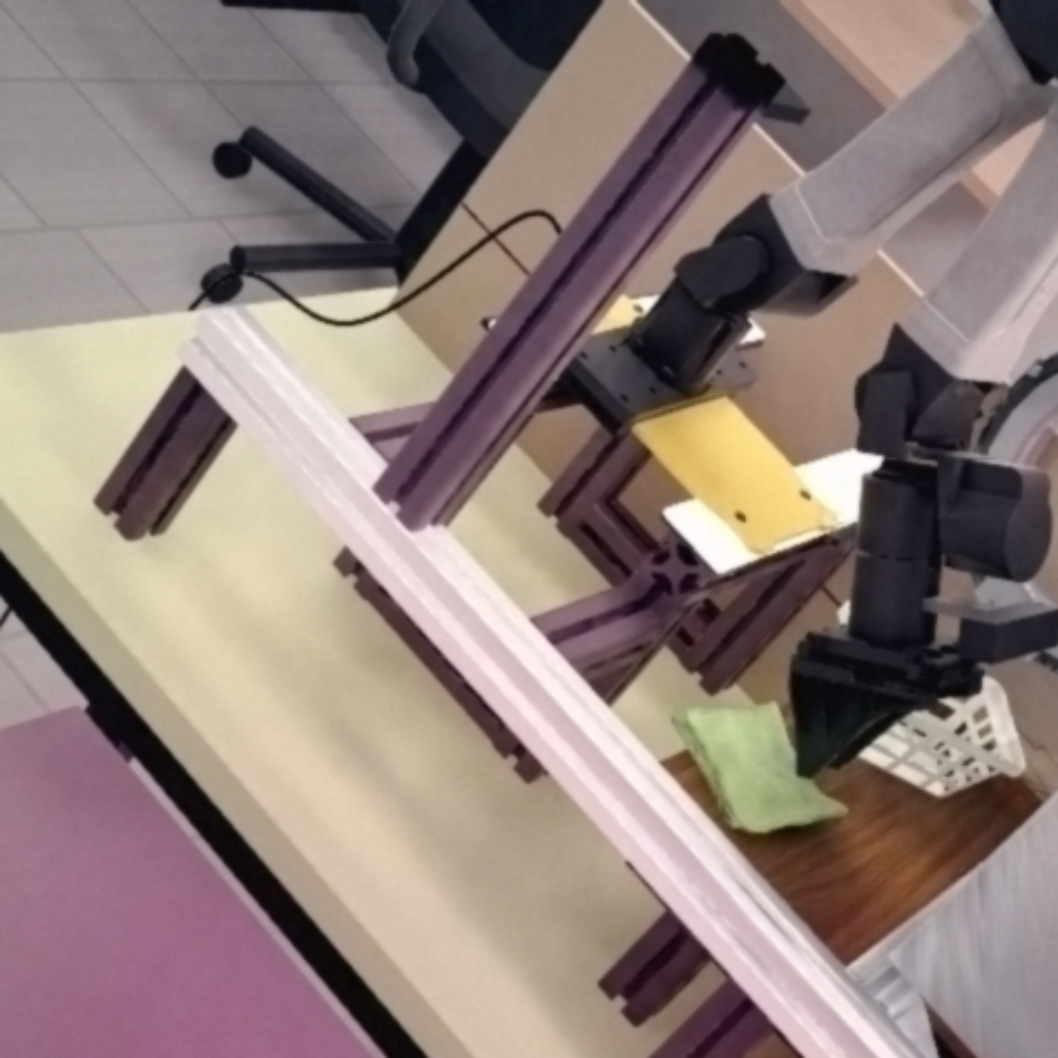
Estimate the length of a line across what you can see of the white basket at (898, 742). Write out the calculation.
Actual size ≈ 9.5 cm
Opposite edges: (899, 776), (1013, 719)
Size in pixels = sqrt((1013 - 899)^2 + (776 - 719)^2) = 127 px
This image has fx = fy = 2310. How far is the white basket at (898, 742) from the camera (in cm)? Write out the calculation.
Depth = focal length * actual size / size in pixels = 2310 * 9.5 / 127 = 172.8 cm
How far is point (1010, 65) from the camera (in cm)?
137.9
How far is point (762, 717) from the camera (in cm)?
155.4
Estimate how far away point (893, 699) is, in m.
1.47
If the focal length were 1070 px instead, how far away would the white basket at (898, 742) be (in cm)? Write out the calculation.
Depth = focal length * actual size / size in pixels = 1070 * 9.5 / 127 = 80.0 cm
